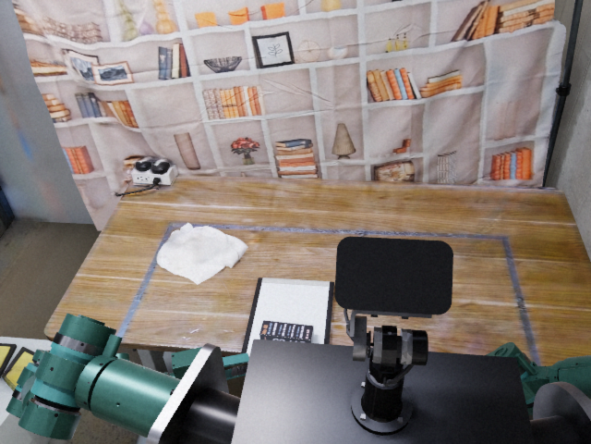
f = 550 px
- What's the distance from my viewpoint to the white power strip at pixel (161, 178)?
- roughly 6.3 ft
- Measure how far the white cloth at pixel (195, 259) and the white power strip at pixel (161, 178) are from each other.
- roughly 1.4 ft
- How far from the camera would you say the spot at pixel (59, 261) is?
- roughly 9.6 ft
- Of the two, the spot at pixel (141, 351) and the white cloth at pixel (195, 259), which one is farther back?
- the spot at pixel (141, 351)
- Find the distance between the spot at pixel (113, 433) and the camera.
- roughly 7.1 ft
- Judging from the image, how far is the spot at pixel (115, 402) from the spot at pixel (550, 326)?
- roughly 3.7 ft
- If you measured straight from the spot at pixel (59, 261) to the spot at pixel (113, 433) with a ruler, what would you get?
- roughly 3.7 ft
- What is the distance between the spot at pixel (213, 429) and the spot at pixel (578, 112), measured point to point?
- roughly 5.2 ft
